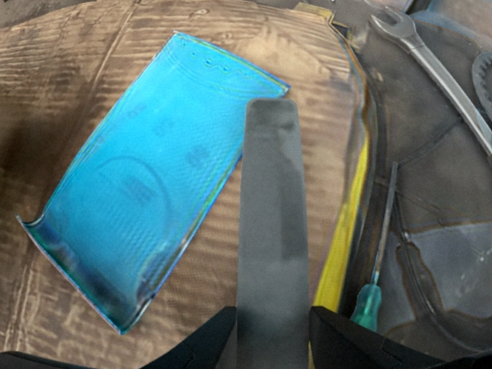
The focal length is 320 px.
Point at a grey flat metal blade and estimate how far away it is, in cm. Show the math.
Location: (265, 306)
Opposite edges: (237, 269), (308, 271)
Size in pixels = sqrt((308 - 237)**2 + (271 - 269)**2) = 71 px
Real size ~ 2.5 cm
Depth = focal length * real size / size in pixels = 320 * 2.5 / 71 = 11.3 cm
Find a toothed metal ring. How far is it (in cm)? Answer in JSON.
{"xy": [487, 56], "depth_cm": 22.1}
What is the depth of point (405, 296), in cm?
16.6
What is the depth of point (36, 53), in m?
0.212
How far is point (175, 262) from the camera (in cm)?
15.8
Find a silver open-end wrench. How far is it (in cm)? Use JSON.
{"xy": [401, 34], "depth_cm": 21.7}
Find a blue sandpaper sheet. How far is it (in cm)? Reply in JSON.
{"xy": [102, 239], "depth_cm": 16.0}
